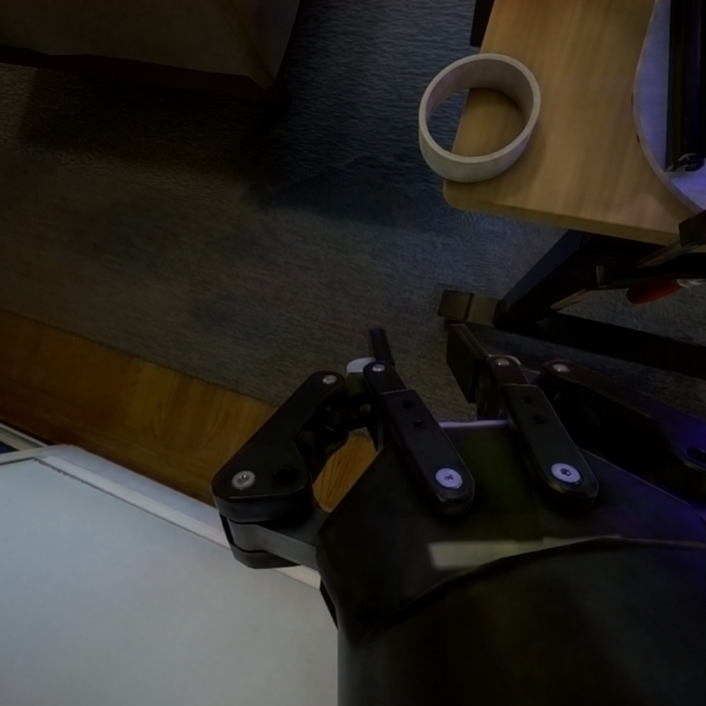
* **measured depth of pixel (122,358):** 1221 mm
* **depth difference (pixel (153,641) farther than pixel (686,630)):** 589 mm
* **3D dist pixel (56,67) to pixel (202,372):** 1061 mm
